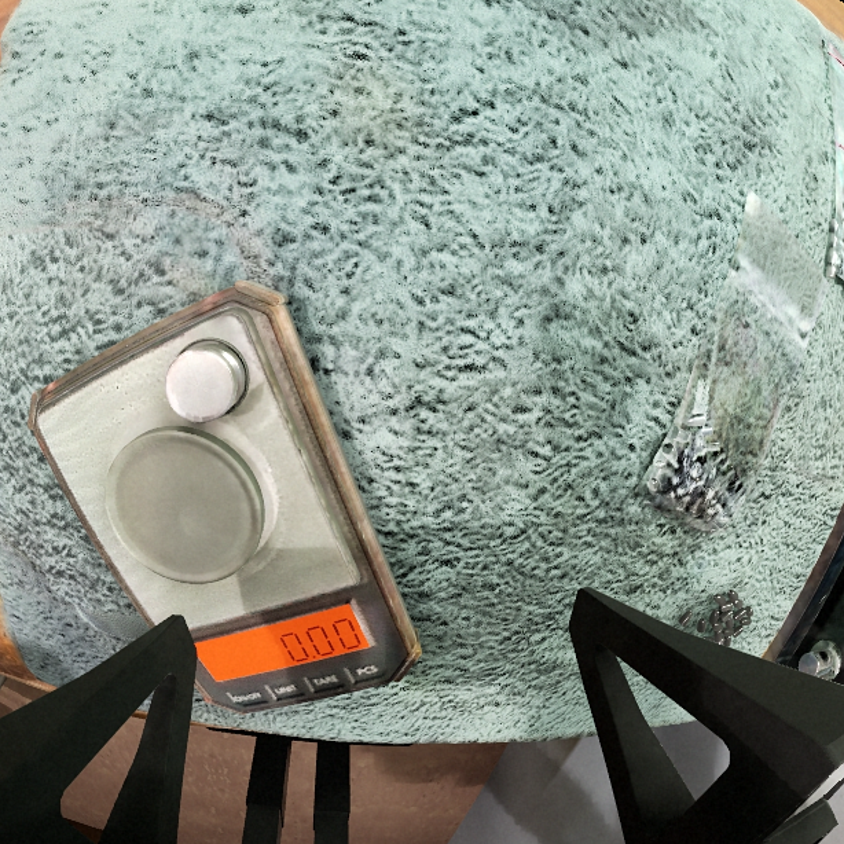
Are the gripper and the digital scale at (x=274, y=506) aligned to within 2 centimetres? (yes/no)
=> No
Identify whether the end effector should move up or down in the wrist image to point at the spot at (x=175, y=125).
=> Up
The small steel weight and the spot at (x=360, y=560), which one is more close to the robot fingers?
=> The spot at (x=360, y=560)
For the fingers to point straight at the spot at (x=821, y=230), how much horizontal and vertical travel is needed in centimeters?
=> Right 17.7 centimetres; up 12.3 centimetres
Give the lateral move that would center the gripper on the spot at (x=175, y=125). In centimeters, please.
=> Left 5.5 centimetres
How far in front of the end effector tip, along its axis, is the digital scale in centimeters?
=> 2.6 centimetres
